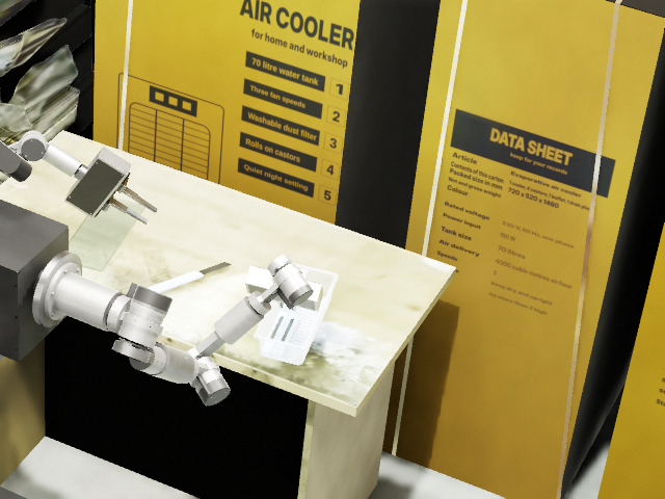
Checking: how far is the spot at pixel (344,175) from my camera right now? No need to be exact.
Approximately 465 centimetres.
Give me the range from the camera to the spot at pixel (595,355). No need to be exact.
Somewhere near 471 centimetres.
Estimate how far the spot at pixel (344,175) lies from the utility knife at (179,280) in the physical scene. No need to be exact.
That's roughly 54 centimetres.
Calculate the distance from the spot at pixel (295,256) to the spot at pixel (255,132). No need to be exact.
36 centimetres or so.
Can you tell how far the utility knife at (179,280) is from the camera? No need to be exact.
About 437 centimetres from the camera.
Checking: how far is the spot at pixel (295,256) from my camera right now? No need to be exact.
450 centimetres.
Please report the distance between the lens and the spot at pixel (237,24). No need to be exact.
Close to 451 centimetres.
